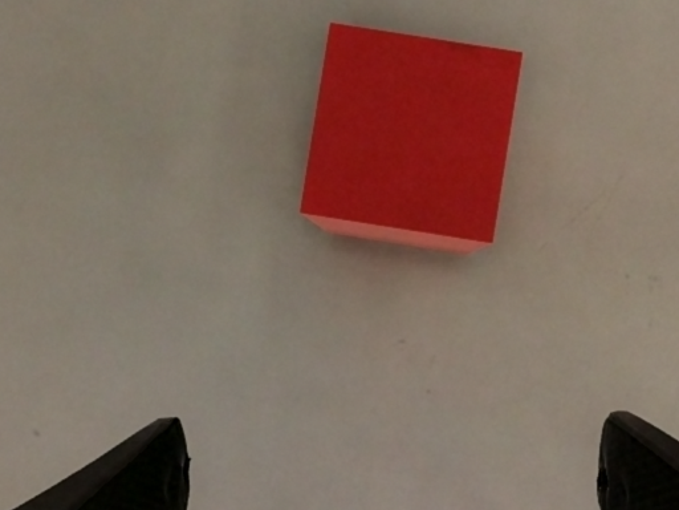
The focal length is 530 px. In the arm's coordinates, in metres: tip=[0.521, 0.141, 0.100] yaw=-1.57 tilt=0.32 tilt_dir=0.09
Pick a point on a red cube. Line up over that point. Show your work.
Red cube: pixel (413, 186)
Where the gripper would land: (397, 397)
Gap right in the picture ≈ 0.004 m
Gap up in the picture ≈ 0.064 m
Picture right, in the arm's axes = (cos(yaw), sin(yaw)) = (cos(-1.57), sin(-1.57)) = (0.001, -1.000)
Picture up, in the arm's axes = (-sin(yaw), cos(yaw)) = (1.000, 0.001)
Move = gap right * picture right + gap up * picture up = 0.004 * (0.001, -1.000) + 0.064 * (1.000, 0.001) = (0.064, -0.004) m
Target = tip + move = (0.521, 0.141) + (0.064, -0.004) = (0.585, 0.137) m
Distance to move = sqrt(0.064^2 + (-0.004)^2) = 0.064 m
Lined up to begin with (within 0.02 m)? 0.064 >= 0.02, so no
